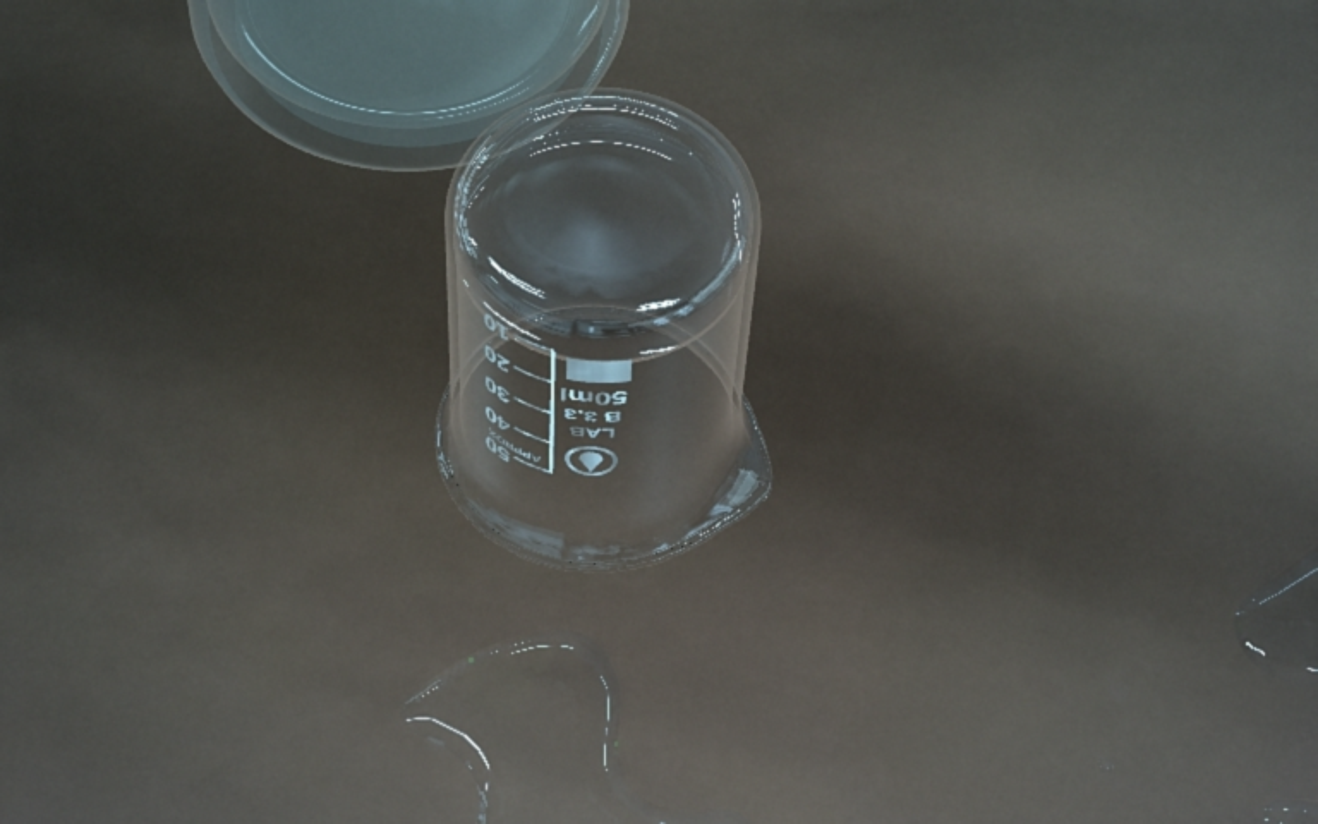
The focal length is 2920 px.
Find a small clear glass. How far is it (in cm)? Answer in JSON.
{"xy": [548, 280], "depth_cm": 38.8}
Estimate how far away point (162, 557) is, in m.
0.431
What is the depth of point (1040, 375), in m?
0.456
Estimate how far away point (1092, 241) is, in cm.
47.1
